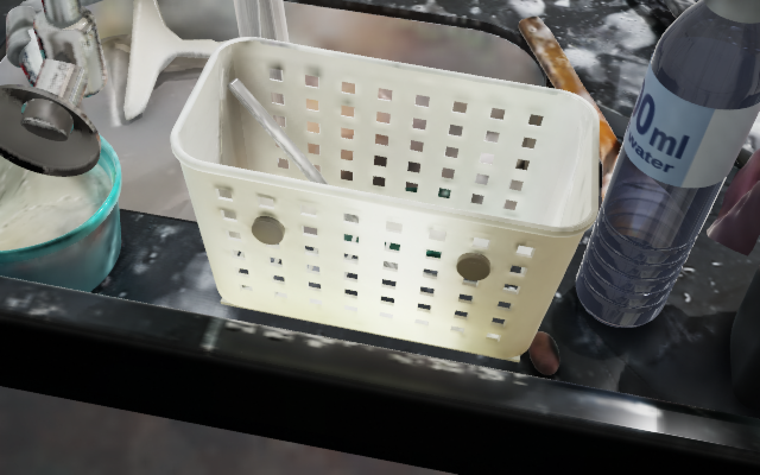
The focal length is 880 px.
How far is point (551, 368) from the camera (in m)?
0.490
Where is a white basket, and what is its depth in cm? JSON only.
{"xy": [257, 214], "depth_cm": 35.7}
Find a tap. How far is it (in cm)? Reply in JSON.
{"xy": [64, 50], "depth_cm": 33.6}
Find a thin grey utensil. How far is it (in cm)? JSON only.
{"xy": [302, 165], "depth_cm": 40.4}
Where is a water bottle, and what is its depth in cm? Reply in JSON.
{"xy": [696, 100], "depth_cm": 38.3}
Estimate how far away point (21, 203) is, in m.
0.508
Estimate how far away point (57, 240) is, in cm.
46.0
